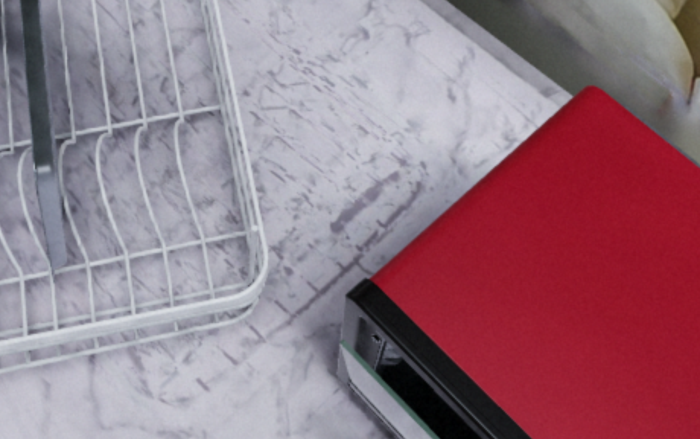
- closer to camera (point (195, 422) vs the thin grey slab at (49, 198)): thin grey slab at (49, 198)
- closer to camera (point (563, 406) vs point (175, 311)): point (563, 406)
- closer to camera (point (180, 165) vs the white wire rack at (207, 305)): white wire rack at (207, 305)
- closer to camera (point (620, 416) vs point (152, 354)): point (620, 416)
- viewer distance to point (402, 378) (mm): 483
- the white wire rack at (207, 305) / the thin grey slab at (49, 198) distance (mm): 109
